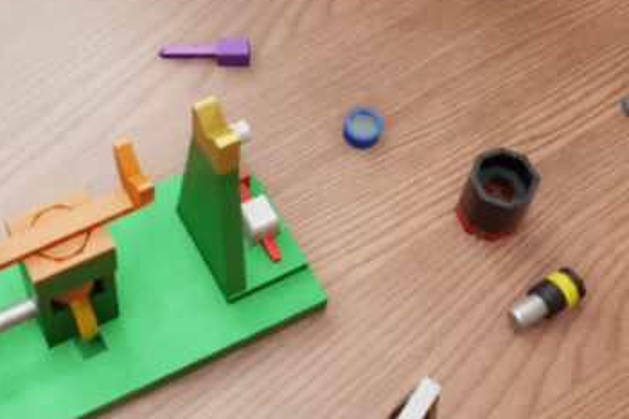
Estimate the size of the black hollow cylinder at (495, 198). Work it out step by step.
Real span ≈ 5.1 cm
Edges: (482, 231), (515, 152)
Apparent span = √((515 - 482)² + (231 - 152)²) = 86 px
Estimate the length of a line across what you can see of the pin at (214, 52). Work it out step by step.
Real span ≈ 6.1 cm
Edges: (158, 52), (249, 52)
Apparent span = 249 - 158 = 91 px
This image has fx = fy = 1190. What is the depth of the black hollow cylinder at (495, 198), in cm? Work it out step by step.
Distance from the camera = focal length · real span / apparent span = 1190 · 5.1 / 86 = 70.6 cm
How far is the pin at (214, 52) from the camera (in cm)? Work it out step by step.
Distance from the camera = focal length · real span / apparent span = 1190 · 6.1 / 91 = 79.8 cm
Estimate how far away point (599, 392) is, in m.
0.672
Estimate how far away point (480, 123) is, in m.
0.764
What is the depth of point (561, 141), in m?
0.756
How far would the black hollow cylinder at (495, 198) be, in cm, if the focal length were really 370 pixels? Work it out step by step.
Distance from the camera = focal length · real span / apparent span = 370 · 5.1 / 86 = 21.9 cm
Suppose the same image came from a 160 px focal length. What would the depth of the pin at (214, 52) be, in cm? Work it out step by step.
Distance from the camera = focal length · real span / apparent span = 160 · 6.1 / 91 = 10.7 cm
